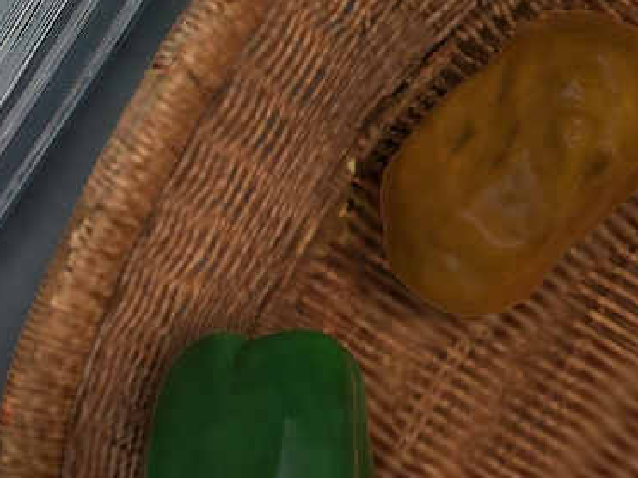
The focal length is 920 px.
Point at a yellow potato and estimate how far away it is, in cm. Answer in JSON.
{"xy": [583, 131], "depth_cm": 23.3}
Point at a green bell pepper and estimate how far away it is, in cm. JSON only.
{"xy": [277, 404], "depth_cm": 24.3}
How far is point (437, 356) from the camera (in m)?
0.30
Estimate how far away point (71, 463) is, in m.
0.28
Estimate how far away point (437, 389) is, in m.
0.29
